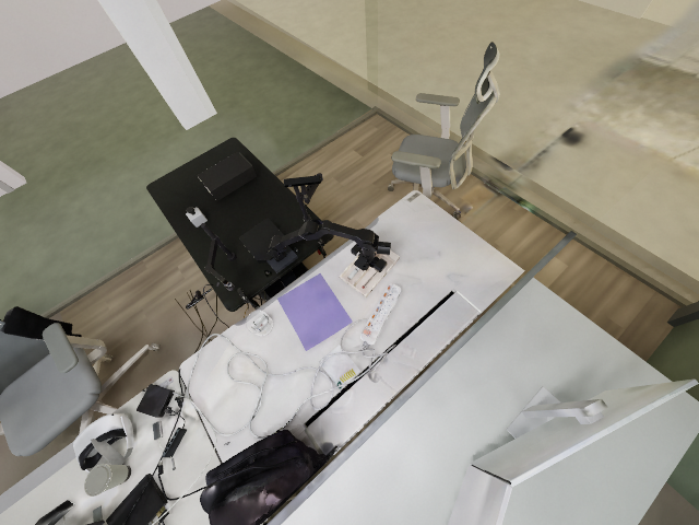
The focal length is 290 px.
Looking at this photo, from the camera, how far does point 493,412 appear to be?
3.860 feet

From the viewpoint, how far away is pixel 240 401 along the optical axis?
128.5 cm

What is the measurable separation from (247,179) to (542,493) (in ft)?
6.78

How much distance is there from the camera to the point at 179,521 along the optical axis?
1.11 meters

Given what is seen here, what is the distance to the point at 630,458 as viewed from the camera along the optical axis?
106.8cm

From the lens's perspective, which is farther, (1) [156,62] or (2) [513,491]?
(1) [156,62]

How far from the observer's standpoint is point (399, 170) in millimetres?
2218

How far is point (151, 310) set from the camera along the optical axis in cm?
235.0

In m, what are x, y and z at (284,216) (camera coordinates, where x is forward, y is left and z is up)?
(1.735, 0.387, 0.276)

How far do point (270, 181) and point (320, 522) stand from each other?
173.3 cm

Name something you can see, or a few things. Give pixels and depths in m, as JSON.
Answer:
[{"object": "white vr headset", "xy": [89, 455], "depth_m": 1.189}, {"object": "purple flat sheet", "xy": [307, 308], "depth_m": 1.461}, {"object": "black bag", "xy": [261, 482], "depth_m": 0.778}, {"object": "chair", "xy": [454, 158], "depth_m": 1.936}]

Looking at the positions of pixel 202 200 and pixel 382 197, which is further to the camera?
pixel 382 197

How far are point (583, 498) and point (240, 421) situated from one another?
1.32 metres

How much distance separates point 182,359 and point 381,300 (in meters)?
1.65

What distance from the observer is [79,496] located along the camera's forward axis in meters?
1.18

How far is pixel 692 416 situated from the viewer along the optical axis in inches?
43.72

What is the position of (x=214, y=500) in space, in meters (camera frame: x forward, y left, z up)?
(0.785, 0.363, -0.640)

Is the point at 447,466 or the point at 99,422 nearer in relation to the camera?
the point at 447,466
